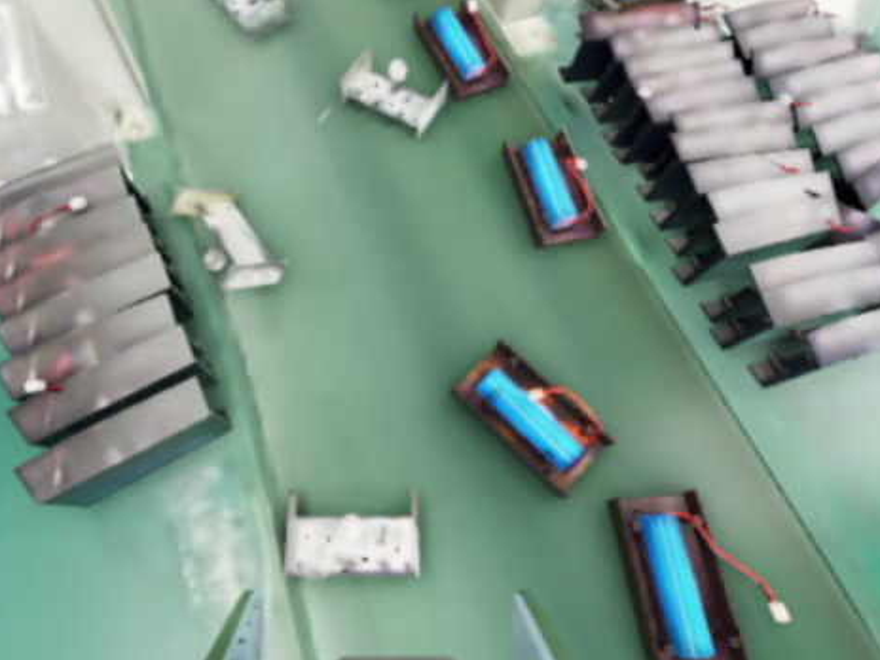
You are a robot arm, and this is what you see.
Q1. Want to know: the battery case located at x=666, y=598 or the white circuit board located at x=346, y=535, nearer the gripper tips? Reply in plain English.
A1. Looks like the white circuit board.

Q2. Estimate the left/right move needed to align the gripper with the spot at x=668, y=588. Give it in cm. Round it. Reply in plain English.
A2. It's 15 cm right.

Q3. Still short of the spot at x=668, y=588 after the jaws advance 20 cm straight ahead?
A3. No.

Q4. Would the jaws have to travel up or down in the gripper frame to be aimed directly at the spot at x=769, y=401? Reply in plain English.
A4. To aim directly at the spot at x=769, y=401, the end effector must shift, in its own frame, up.

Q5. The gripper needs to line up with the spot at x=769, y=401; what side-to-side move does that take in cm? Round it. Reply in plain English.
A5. Approximately 24 cm right.

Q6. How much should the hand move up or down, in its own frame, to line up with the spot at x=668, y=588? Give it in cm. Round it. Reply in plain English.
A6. The up/down move of the end effector in its own frame that lines it up with the spot at x=668, y=588 is 3 cm down.

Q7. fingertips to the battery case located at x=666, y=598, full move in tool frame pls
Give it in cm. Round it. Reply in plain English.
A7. Move 14 cm right, 4 cm down and 8 cm forward.

